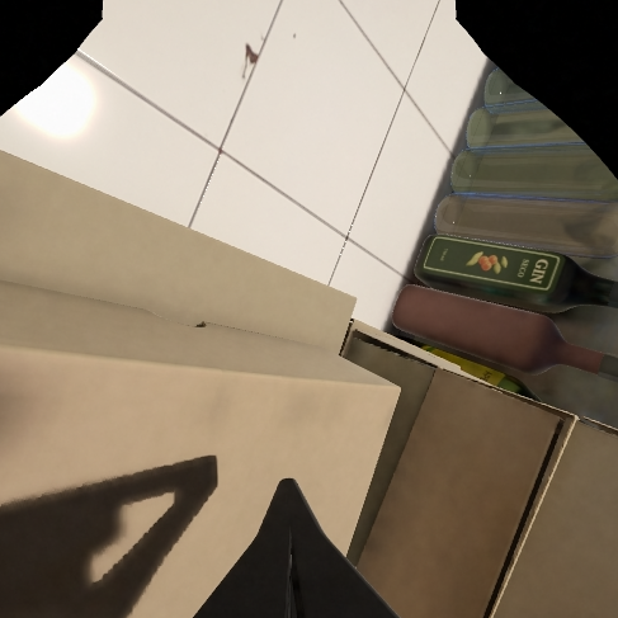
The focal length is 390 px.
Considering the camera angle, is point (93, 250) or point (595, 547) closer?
point (93, 250)

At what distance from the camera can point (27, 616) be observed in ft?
0.360

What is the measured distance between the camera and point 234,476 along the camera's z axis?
15.1cm

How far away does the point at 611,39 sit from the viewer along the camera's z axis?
1.4 cm

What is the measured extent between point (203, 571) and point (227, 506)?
0.087 ft

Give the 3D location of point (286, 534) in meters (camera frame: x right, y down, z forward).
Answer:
(-0.006, 0.049, 0.088)

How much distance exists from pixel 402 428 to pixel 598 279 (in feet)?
1.176

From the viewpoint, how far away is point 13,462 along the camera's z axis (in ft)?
0.317

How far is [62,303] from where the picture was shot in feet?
0.455

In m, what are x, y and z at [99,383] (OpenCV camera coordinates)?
(-0.059, 0.021, 0.106)

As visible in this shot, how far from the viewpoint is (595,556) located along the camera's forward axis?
0.189 m

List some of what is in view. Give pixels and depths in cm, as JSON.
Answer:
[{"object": "reddish-brown bottle", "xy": [533, 339], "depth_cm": 46.9}, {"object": "box", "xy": [137, 258], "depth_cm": 17.1}, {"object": "dark green gin bottle", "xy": [477, 265], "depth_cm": 53.8}]

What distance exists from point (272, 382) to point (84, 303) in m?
0.081

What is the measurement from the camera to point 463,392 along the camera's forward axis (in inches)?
9.41

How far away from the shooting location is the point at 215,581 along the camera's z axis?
0.159 meters

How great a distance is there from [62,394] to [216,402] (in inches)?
1.94

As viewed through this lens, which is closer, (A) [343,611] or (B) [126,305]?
(A) [343,611]

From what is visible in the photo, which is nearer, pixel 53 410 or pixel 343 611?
pixel 343 611
